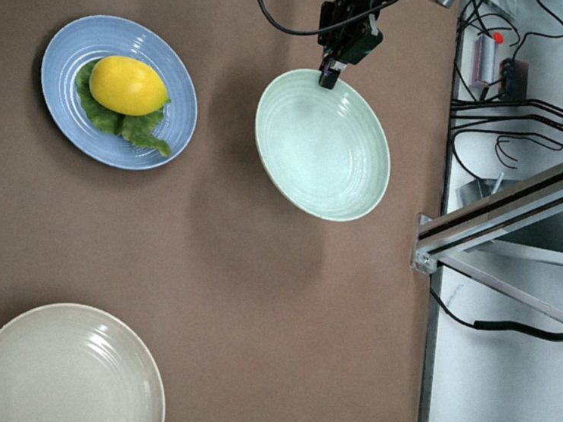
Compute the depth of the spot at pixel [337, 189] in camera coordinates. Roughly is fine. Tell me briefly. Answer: The spot at pixel [337, 189] sits about 113 centimeters away.
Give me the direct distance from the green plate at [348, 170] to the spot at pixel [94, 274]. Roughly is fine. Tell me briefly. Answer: approx 34 centimeters
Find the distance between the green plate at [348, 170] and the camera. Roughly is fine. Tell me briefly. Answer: It's roughly 115 centimeters from the lens.
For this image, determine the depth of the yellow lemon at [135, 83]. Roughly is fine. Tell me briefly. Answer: I'd estimate 104 centimeters.
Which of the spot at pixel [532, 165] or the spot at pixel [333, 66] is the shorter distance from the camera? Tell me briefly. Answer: Closer: the spot at pixel [333, 66]
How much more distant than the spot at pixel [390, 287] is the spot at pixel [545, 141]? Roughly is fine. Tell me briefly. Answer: About 32 centimeters.
